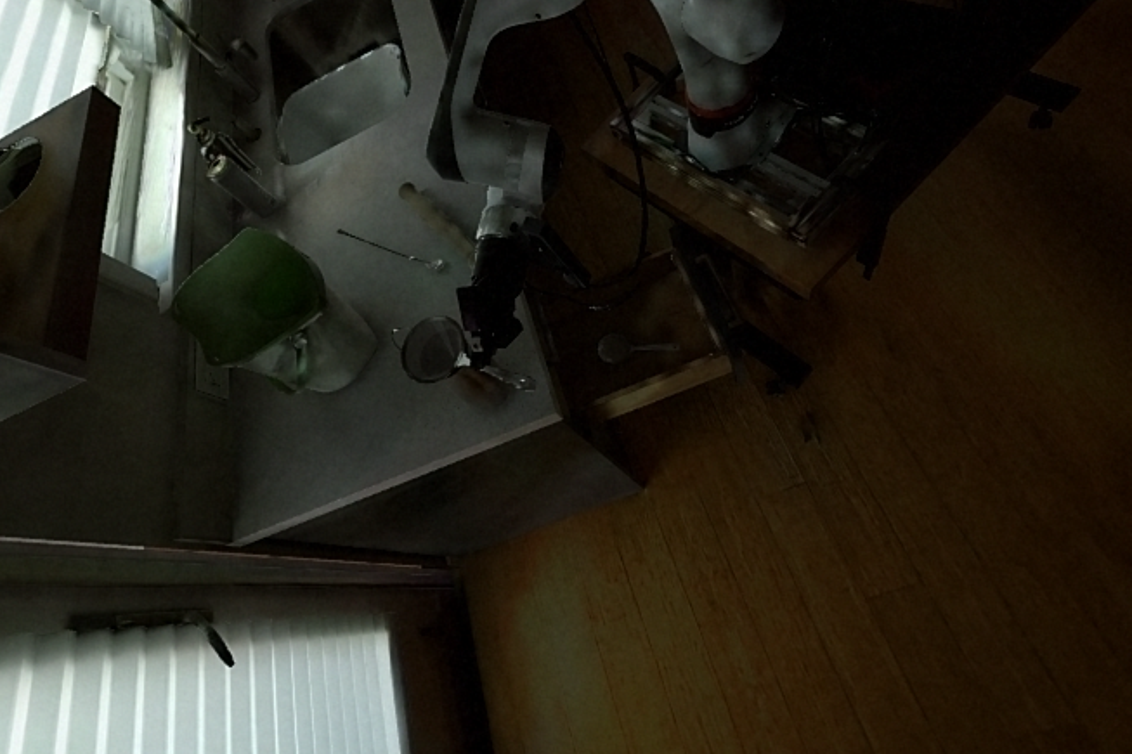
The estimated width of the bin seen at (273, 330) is 7 inches.
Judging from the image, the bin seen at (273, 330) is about 12 inches long.
